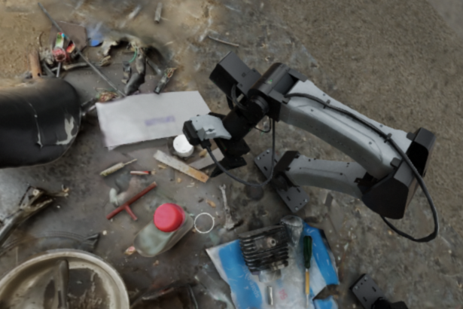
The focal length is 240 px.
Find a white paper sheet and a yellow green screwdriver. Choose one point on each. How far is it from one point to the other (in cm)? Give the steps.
White paper sheet: at (124, 123), depth ≈ 70.3 cm
Yellow green screwdriver: at (309, 251), depth ≈ 67.8 cm
Offset across the image ≈ 64.2 cm
Depth offset = 70.3 - 67.8 = 2.5 cm
Total distance = sqrt(offset across the image^2 + depth offset^2) = sqrt(64.2^2 + 2.5^2) = 64.2 cm
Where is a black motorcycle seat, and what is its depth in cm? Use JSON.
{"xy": [44, 121], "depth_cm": 53.1}
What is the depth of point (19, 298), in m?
0.546
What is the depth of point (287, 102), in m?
0.357
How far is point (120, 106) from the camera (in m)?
0.713
